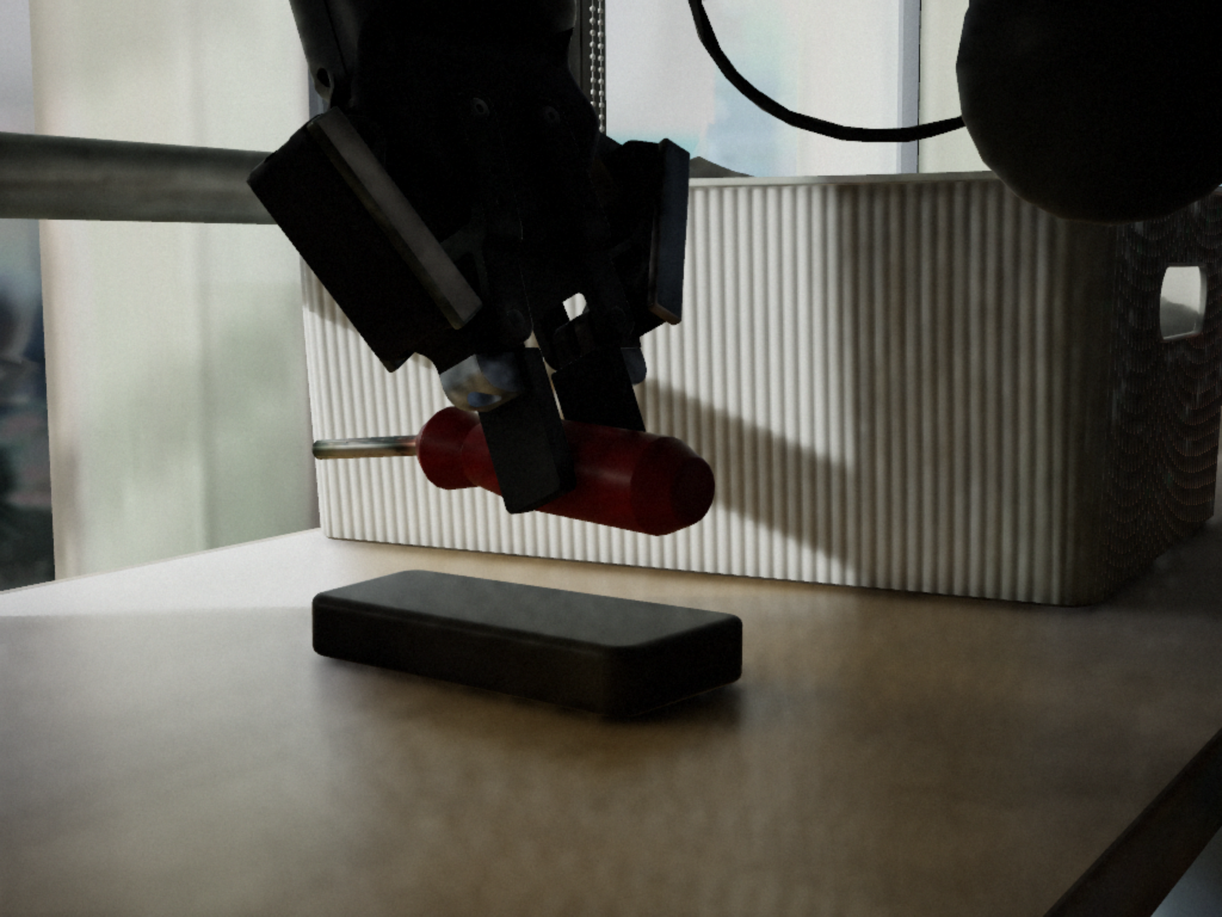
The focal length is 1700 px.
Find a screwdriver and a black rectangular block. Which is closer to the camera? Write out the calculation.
Screwdriver: pixel (652, 466), depth ≈ 41.0 cm
Black rectangular block: pixel (636, 639), depth ≈ 48.3 cm
Comparison: 41.0 < 48.3
Answer: screwdriver
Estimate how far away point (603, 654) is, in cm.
47.3
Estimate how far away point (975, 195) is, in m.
0.616
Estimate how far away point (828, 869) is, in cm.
35.9
